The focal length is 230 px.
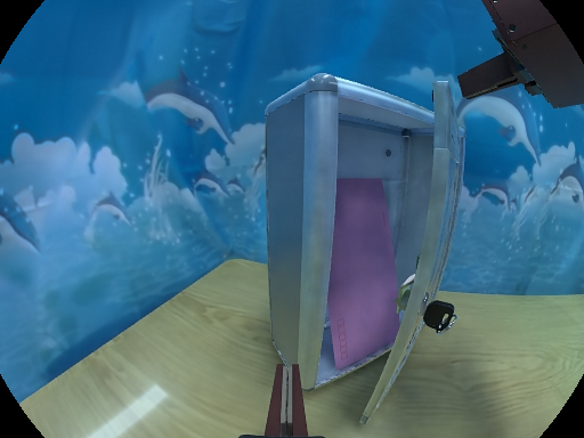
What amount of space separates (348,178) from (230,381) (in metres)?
0.269

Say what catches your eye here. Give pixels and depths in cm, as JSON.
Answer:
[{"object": "small black key", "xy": [432, 311], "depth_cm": 11.8}, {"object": "silver mailbox", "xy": [423, 144], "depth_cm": 25.7}]

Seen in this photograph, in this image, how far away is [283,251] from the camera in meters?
0.187

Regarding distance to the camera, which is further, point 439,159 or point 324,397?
point 324,397

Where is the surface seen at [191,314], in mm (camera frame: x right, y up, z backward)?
(-159, -150, -314)

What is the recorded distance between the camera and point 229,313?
0.326 metres

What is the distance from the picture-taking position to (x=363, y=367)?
0.222m

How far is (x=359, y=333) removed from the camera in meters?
0.234

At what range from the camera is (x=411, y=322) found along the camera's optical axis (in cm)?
10.2

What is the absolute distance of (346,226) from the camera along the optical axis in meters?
0.243

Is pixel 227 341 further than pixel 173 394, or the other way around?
pixel 227 341

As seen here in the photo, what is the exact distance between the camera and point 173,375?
0.197 m

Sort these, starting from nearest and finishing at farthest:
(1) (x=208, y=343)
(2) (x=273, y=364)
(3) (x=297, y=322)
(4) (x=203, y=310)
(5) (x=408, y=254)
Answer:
(3) (x=297, y=322) < (2) (x=273, y=364) < (1) (x=208, y=343) < (5) (x=408, y=254) < (4) (x=203, y=310)

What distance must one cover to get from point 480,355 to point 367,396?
0.177 m

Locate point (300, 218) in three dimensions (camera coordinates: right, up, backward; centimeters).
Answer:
(0.6, 0.0, -15.1)

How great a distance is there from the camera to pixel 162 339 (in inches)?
9.89

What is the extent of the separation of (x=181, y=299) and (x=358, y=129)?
14.92 inches

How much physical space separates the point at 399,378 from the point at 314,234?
216 millimetres
